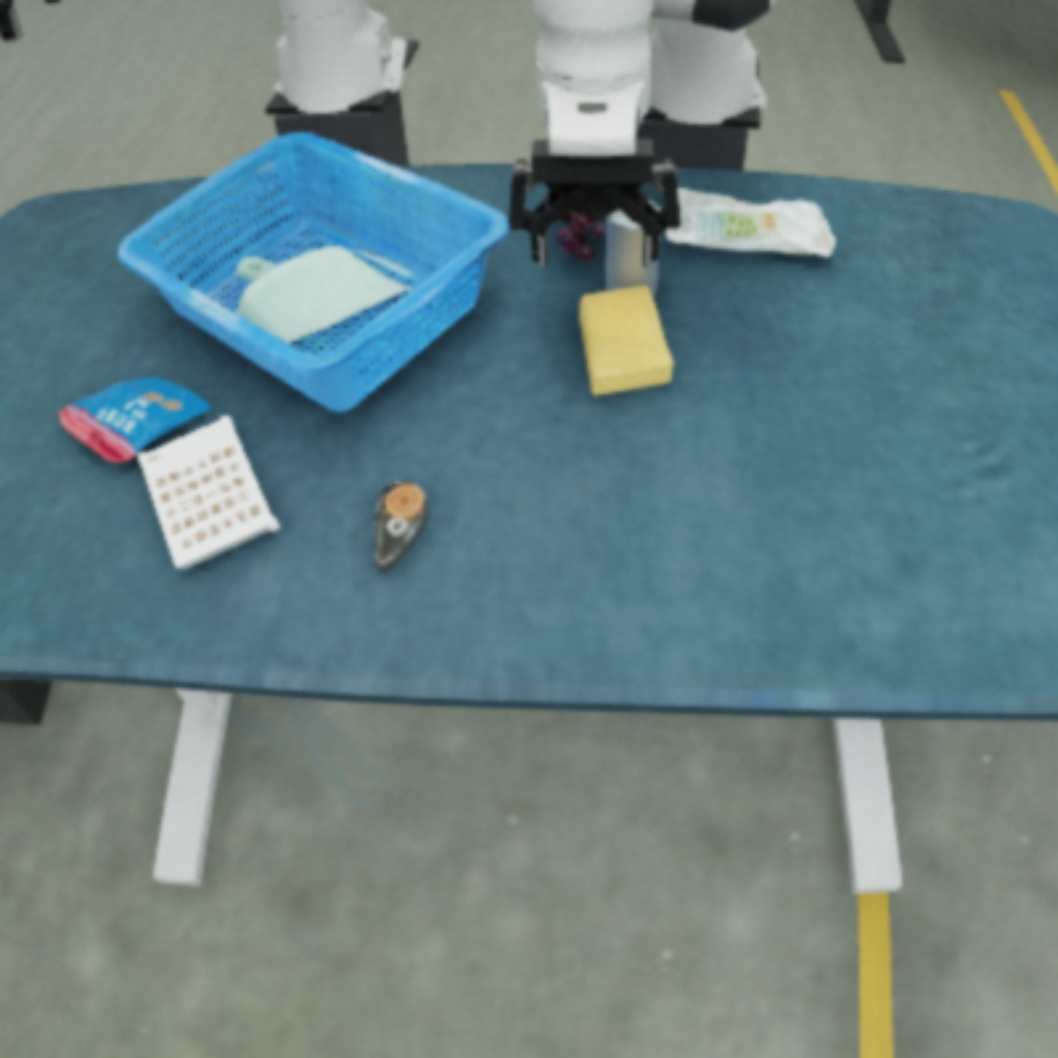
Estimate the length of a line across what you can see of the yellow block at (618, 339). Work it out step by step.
Actual span ~ 7.6 cm
Edge pixels: (584, 346), (663, 332)
Apparent span = sqrt((663 - 584)**2 + (346 - 332)**2) = 80 px
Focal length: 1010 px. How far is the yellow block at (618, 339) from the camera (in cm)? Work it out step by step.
Distance from the camera = focal length * actual span / apparent span = 1010 * 7.6 / 80 = 96.0 cm
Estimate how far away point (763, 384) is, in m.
0.938
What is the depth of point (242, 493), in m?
0.826
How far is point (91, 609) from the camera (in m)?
0.774
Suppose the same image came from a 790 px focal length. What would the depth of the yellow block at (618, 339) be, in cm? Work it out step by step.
Distance from the camera = focal length * actual span / apparent span = 790 * 7.6 / 80 = 75.0 cm
